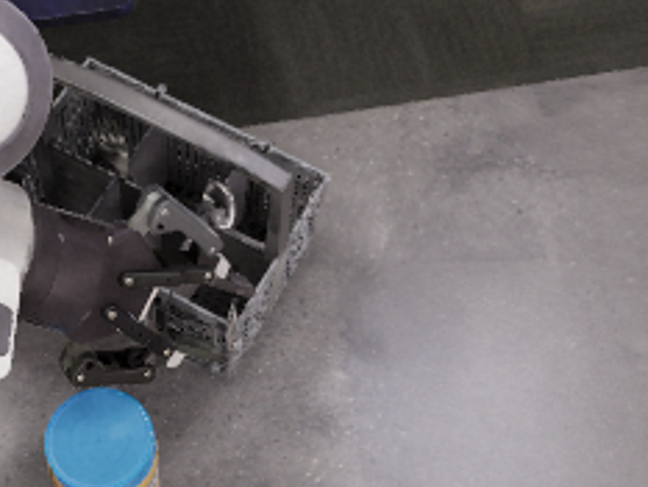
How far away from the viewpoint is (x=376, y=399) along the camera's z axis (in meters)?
1.016

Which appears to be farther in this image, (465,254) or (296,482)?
(465,254)

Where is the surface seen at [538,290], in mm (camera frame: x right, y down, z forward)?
(177, 39, 1075)

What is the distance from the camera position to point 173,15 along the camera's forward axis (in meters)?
2.376

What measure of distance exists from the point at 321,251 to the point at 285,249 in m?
0.136

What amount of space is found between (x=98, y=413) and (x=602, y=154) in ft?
1.730

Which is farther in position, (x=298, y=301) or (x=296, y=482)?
(x=298, y=301)

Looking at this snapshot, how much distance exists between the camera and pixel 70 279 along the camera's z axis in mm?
757

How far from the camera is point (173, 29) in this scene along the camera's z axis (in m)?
2.361

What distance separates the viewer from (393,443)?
3.281 ft

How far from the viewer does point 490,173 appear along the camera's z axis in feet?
3.695

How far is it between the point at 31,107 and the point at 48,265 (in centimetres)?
15.0

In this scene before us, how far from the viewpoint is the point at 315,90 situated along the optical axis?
2.324 metres

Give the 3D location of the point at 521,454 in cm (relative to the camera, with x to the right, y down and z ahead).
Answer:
(15.2, 16.3, 100.5)

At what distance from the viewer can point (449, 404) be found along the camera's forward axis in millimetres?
1020

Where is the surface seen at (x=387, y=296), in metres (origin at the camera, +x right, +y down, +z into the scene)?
(0.052, 0.043, 1.060)

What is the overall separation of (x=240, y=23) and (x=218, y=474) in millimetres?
1523

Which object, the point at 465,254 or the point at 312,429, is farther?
the point at 465,254

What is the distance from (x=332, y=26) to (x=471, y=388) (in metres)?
1.466

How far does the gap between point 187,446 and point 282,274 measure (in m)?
0.151

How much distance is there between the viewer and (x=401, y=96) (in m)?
2.334
